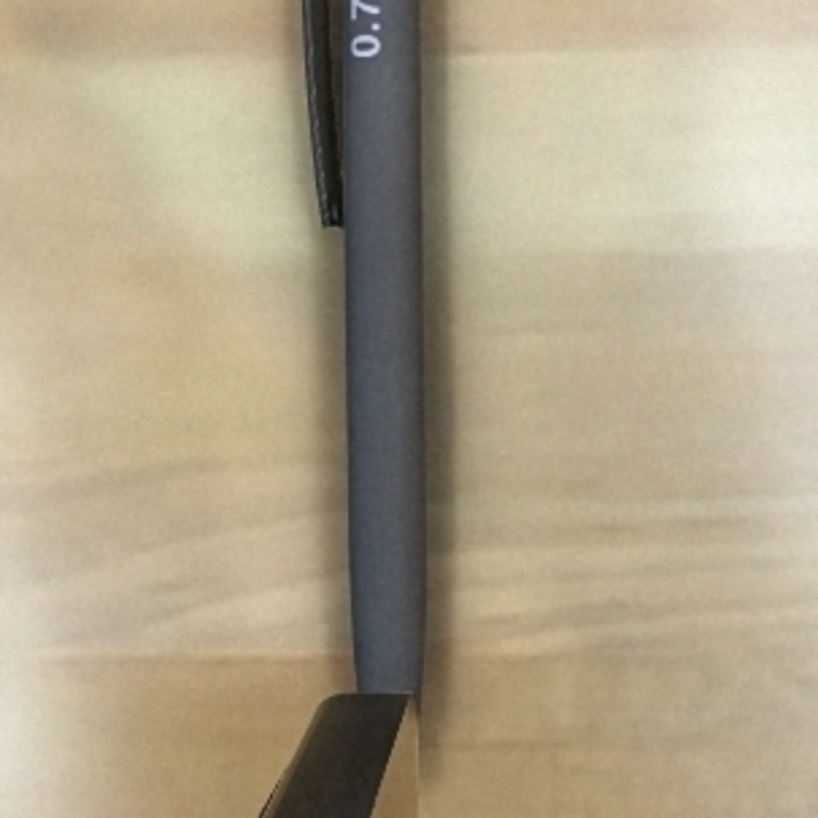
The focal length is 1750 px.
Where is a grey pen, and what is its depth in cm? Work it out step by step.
Pixel: (392, 171)
Edge pixels: (321, 223), (423, 220)
Size in pixels = sqrt((423 - 321)**2 + (223 - 220)**2) = 102 px
Actual size ~ 1.3 cm
Distance from the camera = focal length * actual size / size in pixels = 1750 * 1.3 / 102 = 22.3 cm
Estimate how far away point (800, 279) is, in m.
0.225
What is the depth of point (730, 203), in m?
0.226
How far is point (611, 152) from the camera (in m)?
0.228
